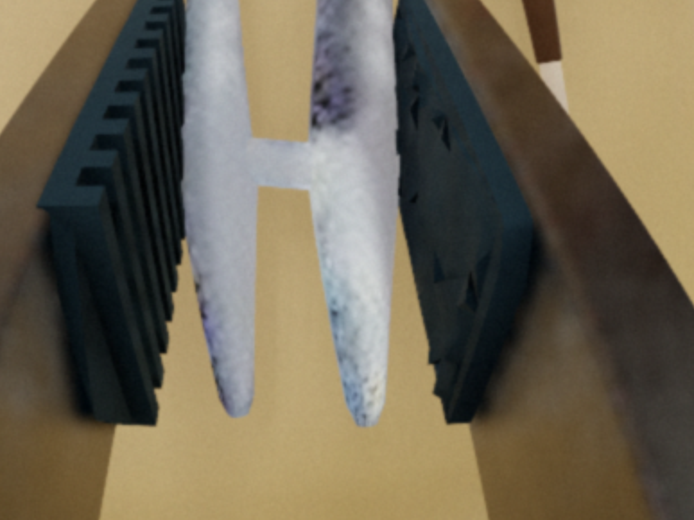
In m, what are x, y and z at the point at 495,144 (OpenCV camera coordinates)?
(0.011, -0.008, 0.045)

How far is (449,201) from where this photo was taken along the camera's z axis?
0.051m

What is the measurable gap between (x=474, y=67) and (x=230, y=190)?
0.030 m

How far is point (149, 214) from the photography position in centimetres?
5.3

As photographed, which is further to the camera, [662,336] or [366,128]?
[366,128]

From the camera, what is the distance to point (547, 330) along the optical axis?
37 mm

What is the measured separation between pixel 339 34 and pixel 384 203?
0.019 meters

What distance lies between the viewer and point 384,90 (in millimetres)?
69

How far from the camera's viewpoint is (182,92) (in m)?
0.068

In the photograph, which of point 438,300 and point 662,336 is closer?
point 662,336

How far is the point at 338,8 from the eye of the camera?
68 mm

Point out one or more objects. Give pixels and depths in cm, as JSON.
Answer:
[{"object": "pale two-pronged utensil", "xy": [217, 207], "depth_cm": 6.9}]

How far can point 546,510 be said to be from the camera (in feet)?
0.120

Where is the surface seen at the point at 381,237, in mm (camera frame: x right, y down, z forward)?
(4, -2, 71)

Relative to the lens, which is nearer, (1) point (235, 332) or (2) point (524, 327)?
(2) point (524, 327)

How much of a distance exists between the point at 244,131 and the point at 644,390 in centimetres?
5.3

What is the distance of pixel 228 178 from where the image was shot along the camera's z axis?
69 mm
